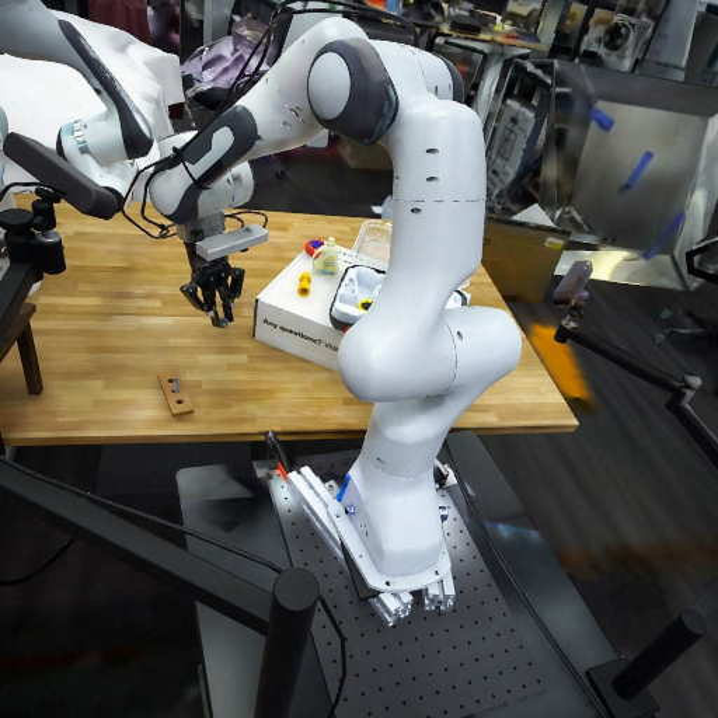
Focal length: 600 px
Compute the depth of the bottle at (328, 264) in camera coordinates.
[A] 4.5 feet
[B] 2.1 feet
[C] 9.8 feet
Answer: [A] 4.5 feet
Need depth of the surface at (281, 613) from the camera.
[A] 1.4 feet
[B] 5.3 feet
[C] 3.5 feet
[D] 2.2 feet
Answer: [A] 1.4 feet
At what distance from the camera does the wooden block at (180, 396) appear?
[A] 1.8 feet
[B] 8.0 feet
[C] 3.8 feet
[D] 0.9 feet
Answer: [C] 3.8 feet
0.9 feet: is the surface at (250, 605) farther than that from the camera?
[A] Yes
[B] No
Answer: [A] Yes
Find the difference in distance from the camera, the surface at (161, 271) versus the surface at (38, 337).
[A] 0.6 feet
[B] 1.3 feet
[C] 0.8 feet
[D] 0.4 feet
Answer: [C] 0.8 feet
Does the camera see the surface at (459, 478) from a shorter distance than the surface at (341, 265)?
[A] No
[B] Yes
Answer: [B] Yes
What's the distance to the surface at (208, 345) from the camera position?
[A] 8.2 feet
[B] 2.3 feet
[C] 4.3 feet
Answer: [C] 4.3 feet
